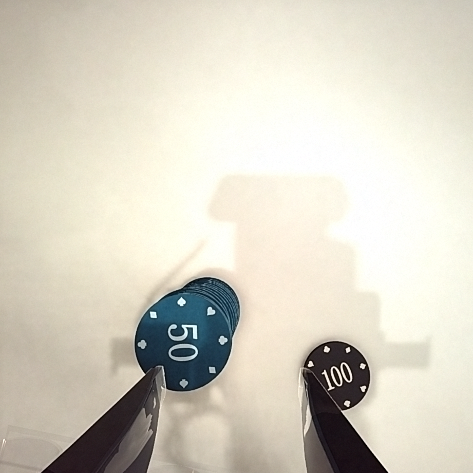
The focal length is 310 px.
For a straight-on approach to point column 42, row 218, shift the end effector 12.1 cm to the left and 2.5 cm up.
Centering the claw on point column 30, row 172 means moving it 13.0 cm to the left and 4.9 cm up.
Aligning the TCP with the blue chip located at column 187, row 355 requires a shift to the left.
